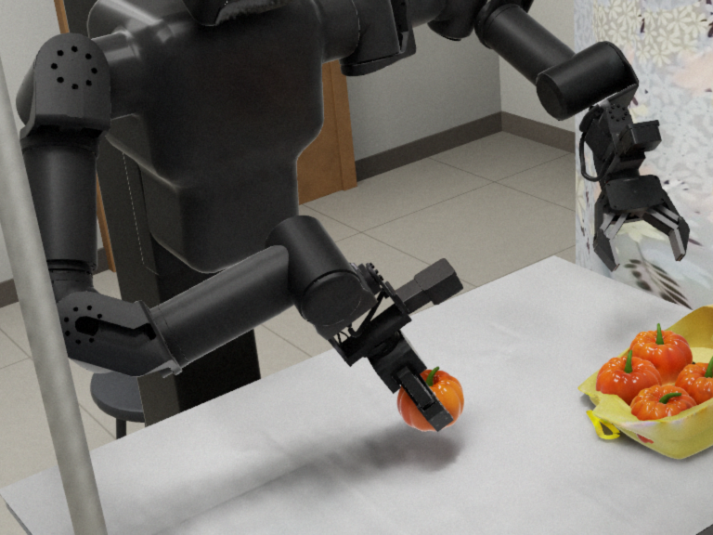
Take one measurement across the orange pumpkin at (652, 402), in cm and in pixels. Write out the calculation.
True size ~ 7.7 cm
Opposite edges: (631, 408), (688, 394)
Size in the image = sqrt((688 - 631)**2 + (408 - 394)**2) = 59 px
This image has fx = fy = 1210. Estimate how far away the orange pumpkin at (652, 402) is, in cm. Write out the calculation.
Depth = focal length * true size / size in the image = 1210 * 7.7 / 59 = 157.9 cm
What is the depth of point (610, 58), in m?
1.75
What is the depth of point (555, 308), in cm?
192.4
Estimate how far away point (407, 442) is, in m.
1.63
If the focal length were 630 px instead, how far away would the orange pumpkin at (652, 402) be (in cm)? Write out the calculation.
Depth = focal length * true size / size in the image = 630 * 7.7 / 59 = 82.2 cm
